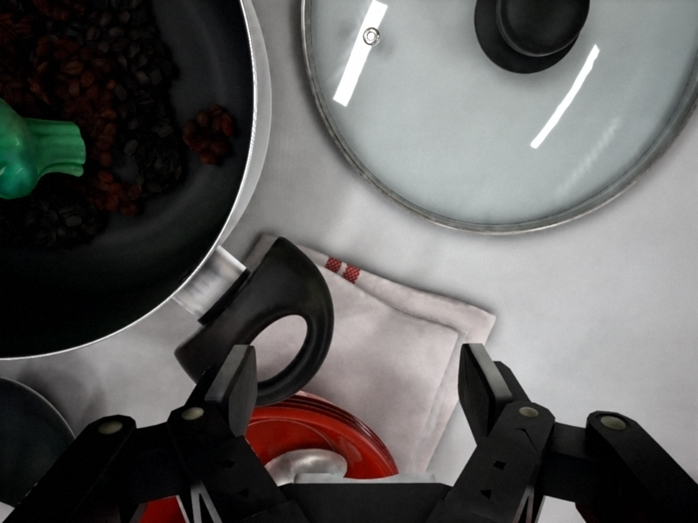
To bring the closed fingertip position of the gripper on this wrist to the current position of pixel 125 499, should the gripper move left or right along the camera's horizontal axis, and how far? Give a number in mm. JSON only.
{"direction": "left", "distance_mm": 56}

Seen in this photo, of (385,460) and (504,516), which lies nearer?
(504,516)

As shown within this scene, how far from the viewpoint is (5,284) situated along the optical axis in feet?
0.998

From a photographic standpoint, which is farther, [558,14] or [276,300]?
[558,14]

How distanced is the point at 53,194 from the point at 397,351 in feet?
0.772

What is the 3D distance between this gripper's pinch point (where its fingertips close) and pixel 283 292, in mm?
59

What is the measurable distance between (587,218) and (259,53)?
0.234m

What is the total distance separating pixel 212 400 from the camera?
0.443ft

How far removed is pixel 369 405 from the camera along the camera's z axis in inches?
13.89

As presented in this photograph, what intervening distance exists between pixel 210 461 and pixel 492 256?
269 millimetres

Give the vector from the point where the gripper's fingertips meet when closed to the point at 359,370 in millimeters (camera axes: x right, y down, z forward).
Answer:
(4, 40, 164)

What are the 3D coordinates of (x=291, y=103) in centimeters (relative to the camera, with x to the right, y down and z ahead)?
(-3.5, -9.6, 31.0)

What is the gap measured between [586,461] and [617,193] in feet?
0.804

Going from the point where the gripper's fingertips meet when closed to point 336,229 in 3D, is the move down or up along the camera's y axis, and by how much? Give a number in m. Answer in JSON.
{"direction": "up", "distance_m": 0.055}

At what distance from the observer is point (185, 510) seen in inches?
4.84

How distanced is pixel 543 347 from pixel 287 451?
0.190m

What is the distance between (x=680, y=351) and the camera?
1.184 ft

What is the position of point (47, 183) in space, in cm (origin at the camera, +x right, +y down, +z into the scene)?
(-18.1, -4.7, 30.7)

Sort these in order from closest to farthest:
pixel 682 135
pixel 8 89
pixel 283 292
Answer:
pixel 283 292, pixel 8 89, pixel 682 135

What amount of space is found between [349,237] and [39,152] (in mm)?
181

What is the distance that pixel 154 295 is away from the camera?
27.0 centimetres

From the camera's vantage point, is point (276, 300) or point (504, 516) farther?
point (276, 300)

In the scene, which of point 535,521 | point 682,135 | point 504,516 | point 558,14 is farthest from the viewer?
point 682,135

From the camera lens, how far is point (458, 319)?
0.339 meters

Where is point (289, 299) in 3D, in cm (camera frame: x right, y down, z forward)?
(-2.6, 1.7, 22.6)

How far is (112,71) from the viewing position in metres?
0.290

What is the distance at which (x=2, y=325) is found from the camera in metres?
0.263
